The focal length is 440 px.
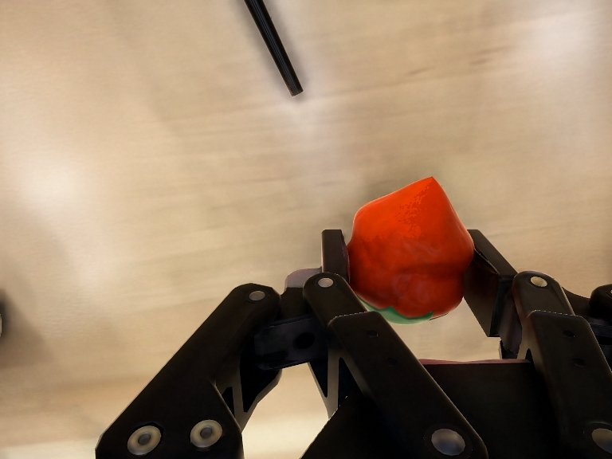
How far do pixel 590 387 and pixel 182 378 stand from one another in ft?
0.24

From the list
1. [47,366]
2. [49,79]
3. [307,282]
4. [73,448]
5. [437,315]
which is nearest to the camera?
[307,282]

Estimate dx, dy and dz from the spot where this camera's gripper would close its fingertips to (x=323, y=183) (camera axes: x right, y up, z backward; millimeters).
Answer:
(-27, 27, -16)

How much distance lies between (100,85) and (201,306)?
0.10 metres

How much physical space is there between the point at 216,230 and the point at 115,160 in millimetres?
49

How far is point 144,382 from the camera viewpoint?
228 mm

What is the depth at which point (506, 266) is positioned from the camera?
13.3 cm

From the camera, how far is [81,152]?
0.18 metres

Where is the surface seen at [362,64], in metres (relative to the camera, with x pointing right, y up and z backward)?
(0.021, 0.061, -0.164)

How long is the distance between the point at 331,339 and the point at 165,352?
0.15 meters

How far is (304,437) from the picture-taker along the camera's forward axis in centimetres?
24.4

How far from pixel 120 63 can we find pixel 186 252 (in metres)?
0.08

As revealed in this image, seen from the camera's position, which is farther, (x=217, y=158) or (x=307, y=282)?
(x=217, y=158)

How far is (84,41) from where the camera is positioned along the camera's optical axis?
0.16m

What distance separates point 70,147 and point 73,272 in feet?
0.19

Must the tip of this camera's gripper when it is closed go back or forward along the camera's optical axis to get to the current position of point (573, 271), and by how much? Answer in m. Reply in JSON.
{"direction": "forward", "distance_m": 0.033}

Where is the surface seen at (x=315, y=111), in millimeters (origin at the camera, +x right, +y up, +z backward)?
(4, 46, -171)

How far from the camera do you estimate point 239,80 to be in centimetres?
16.6

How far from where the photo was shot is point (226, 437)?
74mm

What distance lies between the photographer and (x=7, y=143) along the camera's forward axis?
0.578 ft

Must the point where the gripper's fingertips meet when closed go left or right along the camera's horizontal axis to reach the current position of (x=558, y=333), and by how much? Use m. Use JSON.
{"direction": "right", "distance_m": 0.018}

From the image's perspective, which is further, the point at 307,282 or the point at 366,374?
the point at 307,282

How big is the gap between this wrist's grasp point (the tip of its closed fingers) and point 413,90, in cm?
6.1

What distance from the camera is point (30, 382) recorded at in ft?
0.75

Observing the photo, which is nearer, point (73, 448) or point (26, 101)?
point (26, 101)

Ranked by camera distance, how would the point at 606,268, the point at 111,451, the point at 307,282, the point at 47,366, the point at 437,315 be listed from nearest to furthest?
1. the point at 111,451
2. the point at 307,282
3. the point at 437,315
4. the point at 606,268
5. the point at 47,366

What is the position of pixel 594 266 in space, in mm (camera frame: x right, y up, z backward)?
(129, -17, -199)
